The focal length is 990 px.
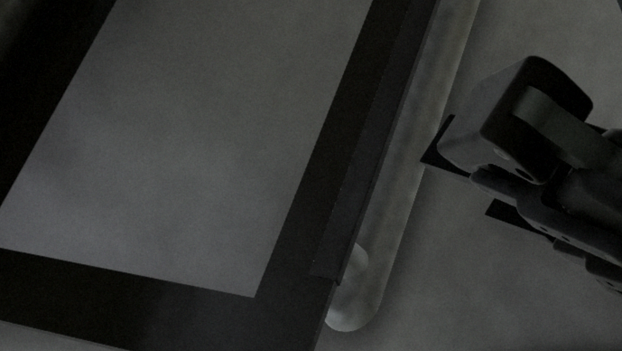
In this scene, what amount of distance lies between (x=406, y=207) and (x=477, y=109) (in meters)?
0.10

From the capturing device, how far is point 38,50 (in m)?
0.44

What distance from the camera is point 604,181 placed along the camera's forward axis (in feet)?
0.84

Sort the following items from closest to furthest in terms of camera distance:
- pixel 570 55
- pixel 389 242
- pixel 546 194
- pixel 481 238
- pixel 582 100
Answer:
pixel 582 100 < pixel 546 194 < pixel 389 242 < pixel 481 238 < pixel 570 55

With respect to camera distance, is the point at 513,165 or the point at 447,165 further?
the point at 447,165

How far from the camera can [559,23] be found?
44.9cm

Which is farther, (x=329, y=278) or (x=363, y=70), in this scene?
(x=363, y=70)

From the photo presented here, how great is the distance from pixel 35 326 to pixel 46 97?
109 mm

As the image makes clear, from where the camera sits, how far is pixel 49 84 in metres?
0.43

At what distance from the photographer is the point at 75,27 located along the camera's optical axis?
44.1 centimetres

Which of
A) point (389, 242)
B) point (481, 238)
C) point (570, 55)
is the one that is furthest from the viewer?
point (570, 55)

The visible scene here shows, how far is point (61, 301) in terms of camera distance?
0.36 metres

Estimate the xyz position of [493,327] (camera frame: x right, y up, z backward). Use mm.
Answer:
(70, -58, -379)

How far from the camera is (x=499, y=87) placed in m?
0.27

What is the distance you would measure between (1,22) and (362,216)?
19.3 cm

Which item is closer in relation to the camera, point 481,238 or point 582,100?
point 582,100

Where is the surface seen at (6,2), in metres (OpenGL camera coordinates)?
(-0.132, 0.075, -0.438)

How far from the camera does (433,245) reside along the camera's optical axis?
40.0cm

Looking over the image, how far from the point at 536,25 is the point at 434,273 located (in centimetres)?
13.2

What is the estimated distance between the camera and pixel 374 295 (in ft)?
1.19

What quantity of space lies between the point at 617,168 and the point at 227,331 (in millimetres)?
142

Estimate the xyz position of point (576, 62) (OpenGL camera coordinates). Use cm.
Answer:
(11.8, 5.0, -43.6)

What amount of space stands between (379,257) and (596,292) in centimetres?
8.7
